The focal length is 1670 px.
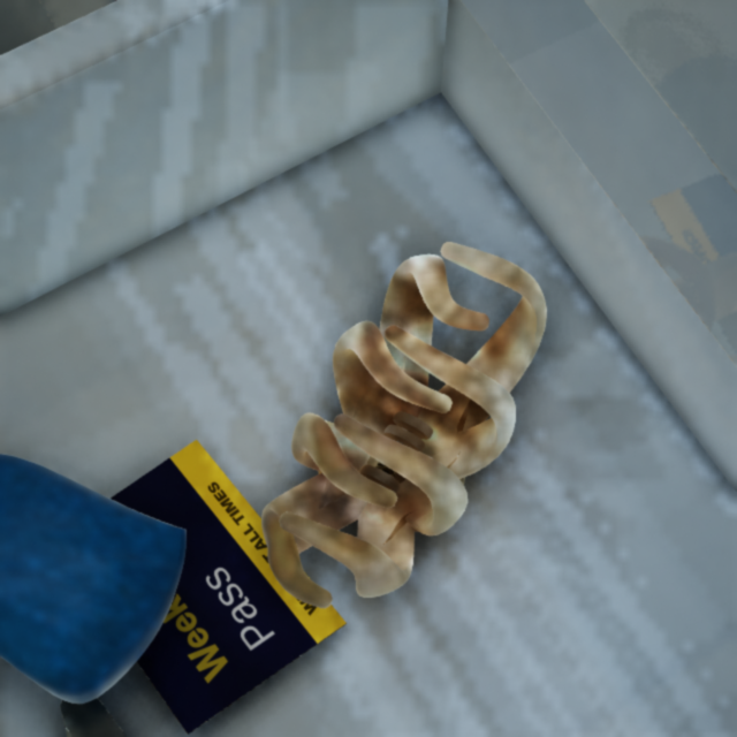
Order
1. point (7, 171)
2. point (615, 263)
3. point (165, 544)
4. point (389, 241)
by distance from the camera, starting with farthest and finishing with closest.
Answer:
point (389, 241) > point (615, 263) > point (7, 171) > point (165, 544)

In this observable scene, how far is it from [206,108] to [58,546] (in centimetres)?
10.0

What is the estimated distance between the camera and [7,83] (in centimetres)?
30.7

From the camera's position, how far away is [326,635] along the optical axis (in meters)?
0.33

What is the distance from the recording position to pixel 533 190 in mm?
368

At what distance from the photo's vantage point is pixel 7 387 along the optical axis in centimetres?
35.8

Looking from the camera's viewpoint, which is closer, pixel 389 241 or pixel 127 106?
pixel 127 106

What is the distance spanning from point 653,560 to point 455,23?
0.12 m

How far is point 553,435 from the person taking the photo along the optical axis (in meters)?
0.35

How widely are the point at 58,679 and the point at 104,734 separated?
41mm

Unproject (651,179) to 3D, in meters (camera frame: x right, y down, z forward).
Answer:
(0.040, -0.027, 0.237)

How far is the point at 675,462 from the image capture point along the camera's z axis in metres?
0.35

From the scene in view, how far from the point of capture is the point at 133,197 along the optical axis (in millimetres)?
355

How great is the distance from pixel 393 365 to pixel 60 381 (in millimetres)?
78

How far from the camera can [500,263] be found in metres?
0.34

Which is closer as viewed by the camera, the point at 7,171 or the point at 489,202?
the point at 7,171

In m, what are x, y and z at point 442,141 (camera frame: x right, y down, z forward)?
(0.017, -0.052, 0.385)

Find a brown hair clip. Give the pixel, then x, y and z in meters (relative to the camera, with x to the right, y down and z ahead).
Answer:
(386, 472), at (0.004, 0.021, 0.342)
